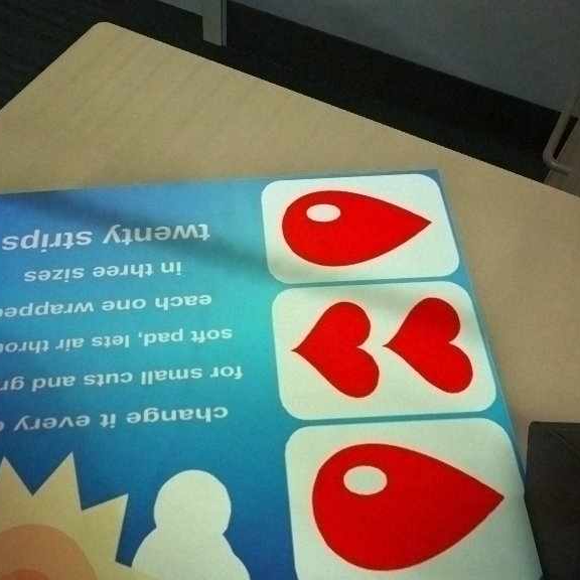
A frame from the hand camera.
Sideways move to line up with pixel <431, 239>, please.
A. left by 3.9 centimeters
B. right by 3.9 centimeters
B
How much should the claw move across and up or down to aim at pixel <145, 107>?
A. left by 0.8 centimeters / down by 5.0 centimeters
B. left by 0.8 centimeters / up by 5.0 centimeters
B
How far does the hand have to reach forward to get level with pixel <145, 107>?
A. 30.0 centimeters
B. 19.7 centimeters
C. 12.9 centimeters
D. 8.4 centimeters
D
Does the direction the gripper faces take it within 3 centimeters of pixel <177, 104>?
A. Yes
B. No
B
how far till the fingertips are even with pixel <177, 104>
A. 14.5 centimeters
B. 8.5 centimeters
C. 24.7 centimeters
B
